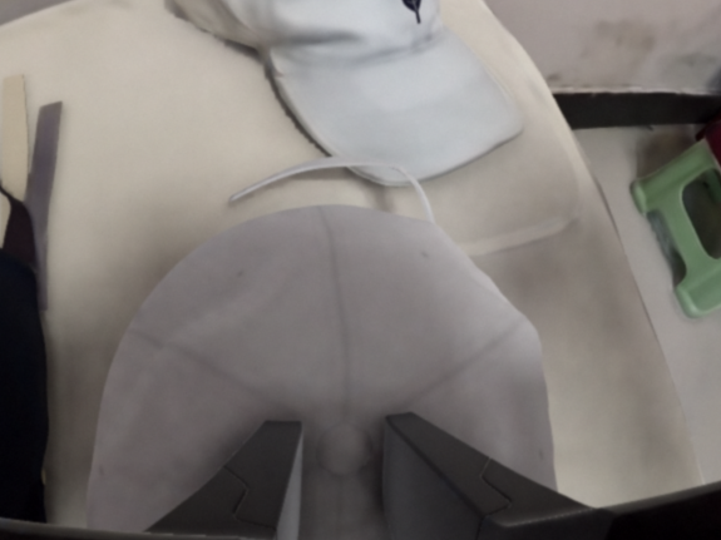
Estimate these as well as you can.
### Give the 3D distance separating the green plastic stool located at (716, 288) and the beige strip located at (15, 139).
My estimate is 1055 mm.

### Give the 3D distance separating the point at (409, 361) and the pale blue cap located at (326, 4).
My estimate is 231 mm.

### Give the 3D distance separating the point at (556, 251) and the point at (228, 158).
My estimate is 211 mm.

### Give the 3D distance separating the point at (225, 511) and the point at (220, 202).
My estimate is 251 mm.

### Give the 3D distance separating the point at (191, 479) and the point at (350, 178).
My estimate is 240 mm.

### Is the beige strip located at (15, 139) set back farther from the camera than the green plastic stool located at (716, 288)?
No.

